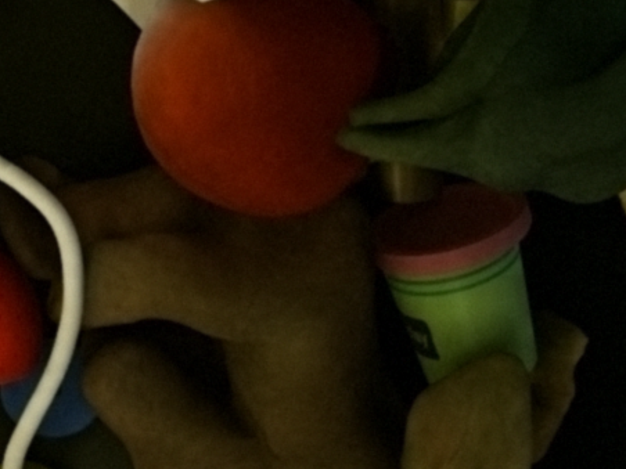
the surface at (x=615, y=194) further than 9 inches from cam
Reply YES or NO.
YES

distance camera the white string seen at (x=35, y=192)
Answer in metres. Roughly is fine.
0.47 metres

